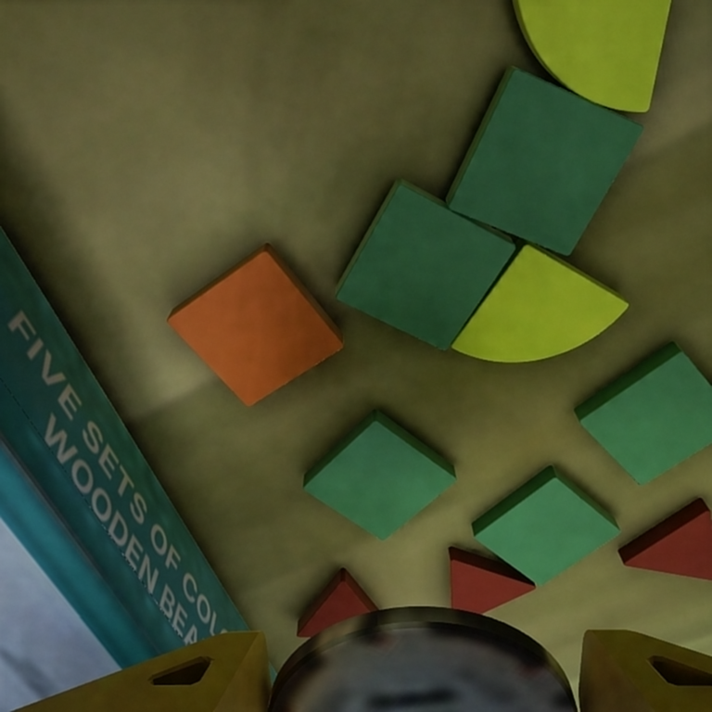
1. Depth-wise, which is further back, the red triangle tile located at (667, 540) or the orange square tile located at (263, 296)? Reply in plain English.
From the camera's viewpoint, the farther of the red triangle tile located at (667, 540) and the orange square tile located at (263, 296) is the red triangle tile.
2. Please compute the straight-line distance between point (298, 457) and the green square tile located at (361, 477). Reply in plain English.
distance from point (298, 457) to the green square tile located at (361, 477) is roughly 1.6 cm
3. Camera distance of the green square tile located at (361, 477)? Reply in plain English.
The green square tile located at (361, 477) appears at a camera distance of 15.3 cm.
